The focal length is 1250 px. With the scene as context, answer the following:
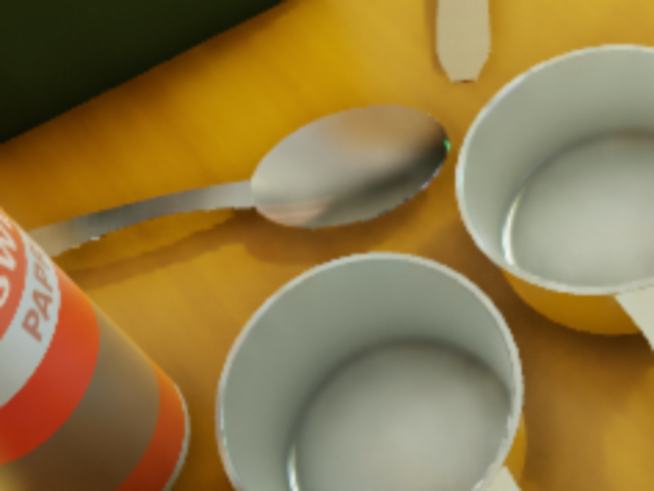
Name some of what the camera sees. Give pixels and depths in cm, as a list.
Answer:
- spoon [329, 158]: 32.9 cm
- metal measuring cups [423, 478]: 27.7 cm
- fork [453, 34]: 33.6 cm

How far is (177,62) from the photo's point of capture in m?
0.369

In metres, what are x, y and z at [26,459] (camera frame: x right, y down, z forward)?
(-0.061, 0.043, 0.256)

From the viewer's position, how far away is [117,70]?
366 mm

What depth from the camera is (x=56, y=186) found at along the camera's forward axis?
0.359 metres

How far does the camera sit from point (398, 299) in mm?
278

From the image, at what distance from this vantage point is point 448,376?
0.940 feet

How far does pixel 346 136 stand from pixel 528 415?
0.092 metres

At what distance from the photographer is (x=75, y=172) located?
35.9 cm

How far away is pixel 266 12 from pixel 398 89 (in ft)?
0.182

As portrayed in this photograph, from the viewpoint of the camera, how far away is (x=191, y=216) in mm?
338

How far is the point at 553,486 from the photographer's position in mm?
269

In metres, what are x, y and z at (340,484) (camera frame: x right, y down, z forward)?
(0.003, 0.053, 0.282)

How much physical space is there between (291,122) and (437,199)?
5.2 centimetres

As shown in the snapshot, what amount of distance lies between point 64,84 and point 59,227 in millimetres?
51
